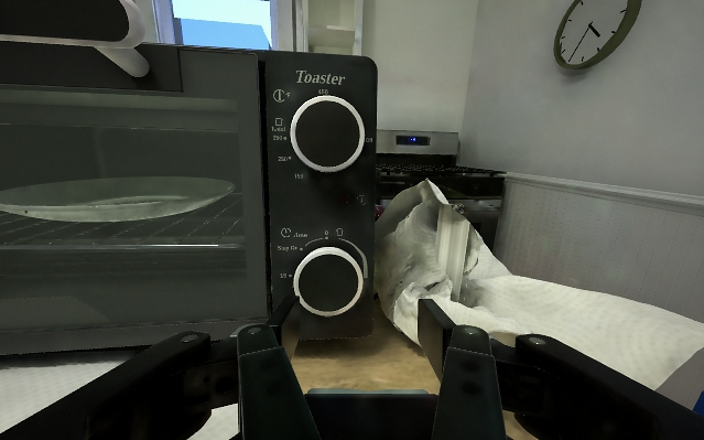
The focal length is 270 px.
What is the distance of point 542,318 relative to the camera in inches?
7.81

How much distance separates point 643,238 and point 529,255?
537mm

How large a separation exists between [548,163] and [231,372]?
1684 mm

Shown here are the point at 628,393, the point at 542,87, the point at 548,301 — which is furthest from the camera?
the point at 542,87

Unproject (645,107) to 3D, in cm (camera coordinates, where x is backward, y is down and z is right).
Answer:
(-96.3, -40.7, 105.9)

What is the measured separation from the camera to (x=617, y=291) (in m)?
1.056

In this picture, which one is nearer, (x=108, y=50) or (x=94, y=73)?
(x=108, y=50)

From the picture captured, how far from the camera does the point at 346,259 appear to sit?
0.162m

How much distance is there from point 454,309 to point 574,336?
0.086m

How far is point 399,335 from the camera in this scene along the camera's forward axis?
0.732 ft

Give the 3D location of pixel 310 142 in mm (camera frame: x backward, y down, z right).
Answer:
(-151, -44, -24)

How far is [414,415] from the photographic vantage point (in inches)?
2.23

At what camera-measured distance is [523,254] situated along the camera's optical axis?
1524mm

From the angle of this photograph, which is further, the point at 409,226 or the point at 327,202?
the point at 409,226

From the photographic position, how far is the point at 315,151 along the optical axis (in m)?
0.152

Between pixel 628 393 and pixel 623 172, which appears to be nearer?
pixel 628 393

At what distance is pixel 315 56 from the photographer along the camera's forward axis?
161 mm

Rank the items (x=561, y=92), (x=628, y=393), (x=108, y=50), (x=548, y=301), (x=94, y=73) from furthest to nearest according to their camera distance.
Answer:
(x=561, y=92) > (x=548, y=301) > (x=94, y=73) > (x=108, y=50) > (x=628, y=393)

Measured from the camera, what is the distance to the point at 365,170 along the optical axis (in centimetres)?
17.4

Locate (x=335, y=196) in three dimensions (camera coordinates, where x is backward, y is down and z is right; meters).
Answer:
(-0.174, -0.015, -0.011)

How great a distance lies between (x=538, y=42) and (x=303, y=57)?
1822mm

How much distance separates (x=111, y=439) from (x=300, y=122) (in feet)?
0.456

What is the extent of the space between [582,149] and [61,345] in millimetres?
1634
